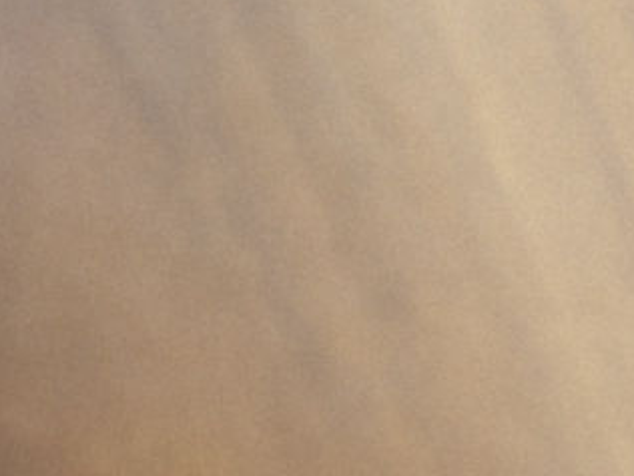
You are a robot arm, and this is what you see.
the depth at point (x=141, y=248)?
around 8.8 centimeters
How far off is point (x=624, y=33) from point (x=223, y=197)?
around 3.0 centimeters
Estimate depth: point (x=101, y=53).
around 8.8 centimeters
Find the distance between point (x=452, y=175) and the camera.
around 9.2 centimeters
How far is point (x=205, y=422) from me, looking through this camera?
around 8.9 centimeters
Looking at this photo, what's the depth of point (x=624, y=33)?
around 9.4 centimeters
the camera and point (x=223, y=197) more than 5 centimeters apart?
yes
